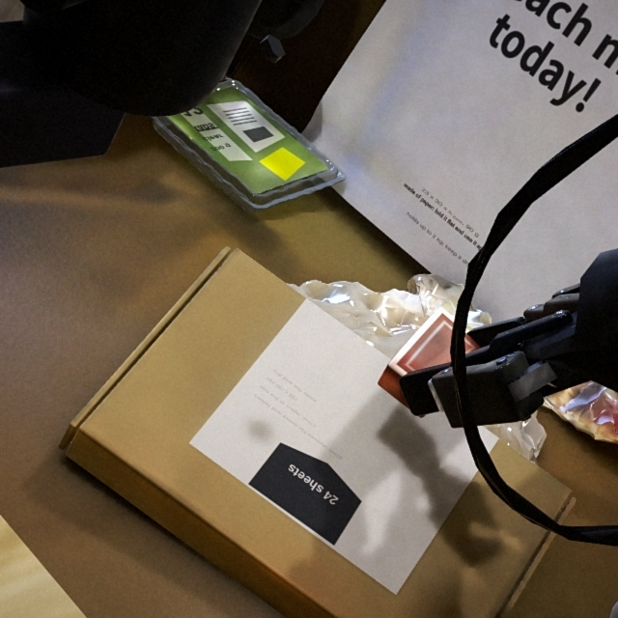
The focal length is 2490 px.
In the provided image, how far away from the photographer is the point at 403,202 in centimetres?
148.2

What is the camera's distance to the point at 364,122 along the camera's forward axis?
1504 millimetres

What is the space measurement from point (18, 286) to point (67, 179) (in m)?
0.12

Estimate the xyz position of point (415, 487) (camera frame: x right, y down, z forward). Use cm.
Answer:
(5.5, 9.1, 127.5)

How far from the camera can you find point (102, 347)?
1302mm

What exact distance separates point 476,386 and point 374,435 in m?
0.14

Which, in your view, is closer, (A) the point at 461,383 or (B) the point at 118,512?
(A) the point at 461,383

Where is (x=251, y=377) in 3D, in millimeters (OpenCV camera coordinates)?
(-30, 35, 1277)

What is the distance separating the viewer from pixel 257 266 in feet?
4.35

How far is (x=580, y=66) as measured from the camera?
1.43 metres

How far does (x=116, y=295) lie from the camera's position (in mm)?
1337

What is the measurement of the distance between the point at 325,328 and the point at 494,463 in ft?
0.37

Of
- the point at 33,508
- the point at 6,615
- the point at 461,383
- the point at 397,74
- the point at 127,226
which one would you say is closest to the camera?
the point at 6,615

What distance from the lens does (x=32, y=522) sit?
1.22m

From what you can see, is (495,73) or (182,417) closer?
(182,417)

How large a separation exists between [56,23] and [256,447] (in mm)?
816

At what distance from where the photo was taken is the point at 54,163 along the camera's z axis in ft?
4.71
